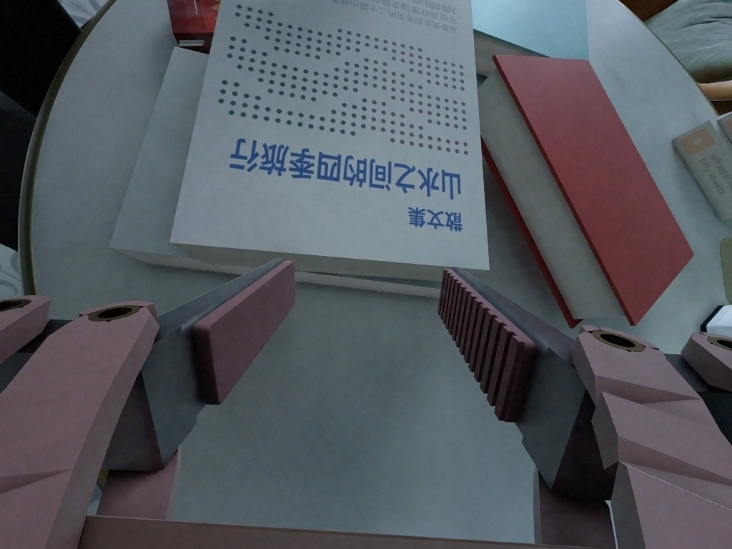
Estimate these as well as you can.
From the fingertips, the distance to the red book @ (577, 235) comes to 174 millimeters.
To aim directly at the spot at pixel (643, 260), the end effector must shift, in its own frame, down.
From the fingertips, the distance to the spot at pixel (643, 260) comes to 233 millimeters.
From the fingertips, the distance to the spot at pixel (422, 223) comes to 58 millimeters.
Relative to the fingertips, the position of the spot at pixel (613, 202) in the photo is higher.
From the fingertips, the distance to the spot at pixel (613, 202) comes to 224 millimeters.
